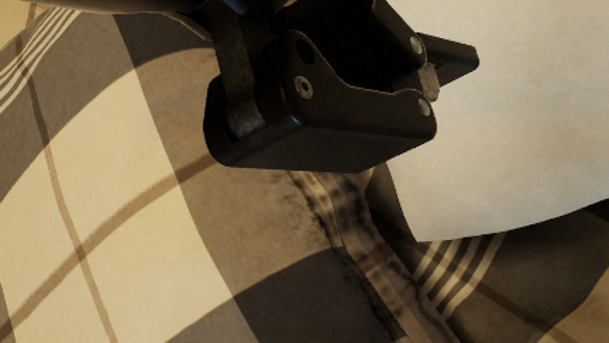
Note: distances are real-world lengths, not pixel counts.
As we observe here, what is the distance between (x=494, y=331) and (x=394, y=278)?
0.070 metres

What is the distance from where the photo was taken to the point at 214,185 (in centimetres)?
43.7

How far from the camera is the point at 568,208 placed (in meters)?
0.424

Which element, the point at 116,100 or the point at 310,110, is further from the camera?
the point at 116,100

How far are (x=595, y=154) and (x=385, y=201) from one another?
168 millimetres

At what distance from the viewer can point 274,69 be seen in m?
0.169

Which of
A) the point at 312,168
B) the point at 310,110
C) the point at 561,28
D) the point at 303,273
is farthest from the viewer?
the point at 303,273

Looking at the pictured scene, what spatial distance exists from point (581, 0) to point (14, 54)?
1.231ft

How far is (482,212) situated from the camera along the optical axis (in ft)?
1.458

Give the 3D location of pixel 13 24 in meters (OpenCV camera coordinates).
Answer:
(-0.275, -0.139, 0.748)

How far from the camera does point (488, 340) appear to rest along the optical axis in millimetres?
471

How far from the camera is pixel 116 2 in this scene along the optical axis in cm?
16.5

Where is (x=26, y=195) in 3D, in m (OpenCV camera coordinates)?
(-0.175, 0.015, 0.494)

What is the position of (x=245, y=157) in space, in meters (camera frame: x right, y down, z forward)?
(-0.013, -0.003, 0.177)

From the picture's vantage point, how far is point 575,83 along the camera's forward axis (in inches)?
15.51

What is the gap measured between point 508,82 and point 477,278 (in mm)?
141

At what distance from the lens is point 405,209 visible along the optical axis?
0.473m

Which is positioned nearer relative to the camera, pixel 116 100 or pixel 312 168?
pixel 312 168

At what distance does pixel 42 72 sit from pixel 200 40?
4.21 inches

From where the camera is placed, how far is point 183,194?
43.6cm

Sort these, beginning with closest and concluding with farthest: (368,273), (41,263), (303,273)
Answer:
(303,273), (368,273), (41,263)

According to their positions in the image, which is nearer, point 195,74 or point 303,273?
point 303,273

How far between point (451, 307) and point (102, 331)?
21.4 centimetres
